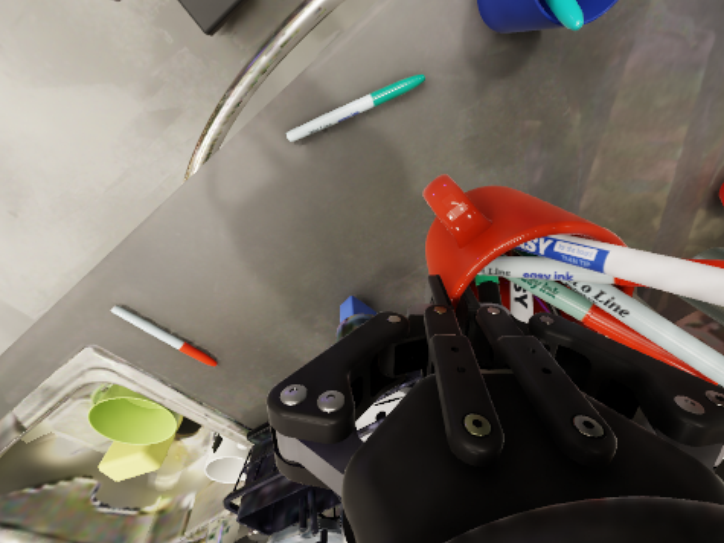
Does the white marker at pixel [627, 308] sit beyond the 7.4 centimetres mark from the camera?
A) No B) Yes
B
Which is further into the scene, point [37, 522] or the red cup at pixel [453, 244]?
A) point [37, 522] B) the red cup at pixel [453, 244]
A
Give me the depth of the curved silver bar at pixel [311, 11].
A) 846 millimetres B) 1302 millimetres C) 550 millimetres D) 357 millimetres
D
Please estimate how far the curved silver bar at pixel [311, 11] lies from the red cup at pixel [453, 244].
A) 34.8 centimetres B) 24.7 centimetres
A
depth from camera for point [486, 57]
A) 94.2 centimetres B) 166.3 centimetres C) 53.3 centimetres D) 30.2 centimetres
D
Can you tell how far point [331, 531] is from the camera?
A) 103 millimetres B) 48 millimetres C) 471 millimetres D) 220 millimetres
C
